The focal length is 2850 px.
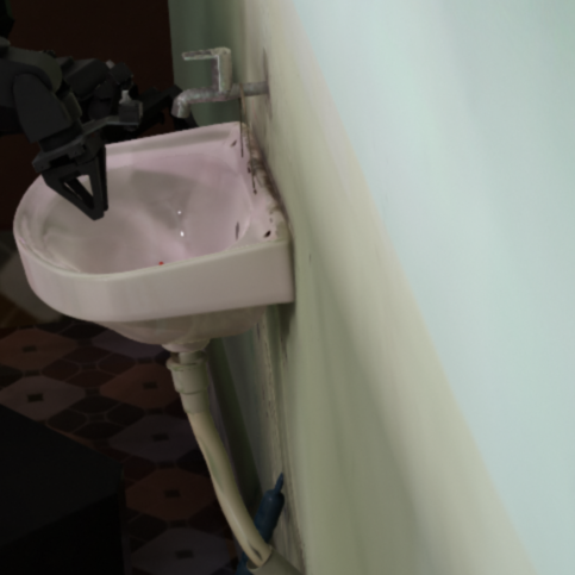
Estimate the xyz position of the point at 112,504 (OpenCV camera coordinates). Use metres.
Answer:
(-0.246, 0.305, 4.012)

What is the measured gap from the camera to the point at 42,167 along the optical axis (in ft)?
11.018

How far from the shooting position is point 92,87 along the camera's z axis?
3.708 meters

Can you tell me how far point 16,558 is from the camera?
12.841 feet

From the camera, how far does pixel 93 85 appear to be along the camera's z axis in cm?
370.9

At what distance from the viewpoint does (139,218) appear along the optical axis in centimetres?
352.5

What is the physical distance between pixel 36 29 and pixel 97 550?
3.983 feet

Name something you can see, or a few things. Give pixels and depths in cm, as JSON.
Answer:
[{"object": "sink drain pipe", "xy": [189, 382], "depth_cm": 345.2}]

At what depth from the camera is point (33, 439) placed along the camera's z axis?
13.689 ft

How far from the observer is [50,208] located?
3.464 metres

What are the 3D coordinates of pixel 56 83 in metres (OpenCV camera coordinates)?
(-0.274, -0.241, 3.365)

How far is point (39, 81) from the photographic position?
3334 millimetres
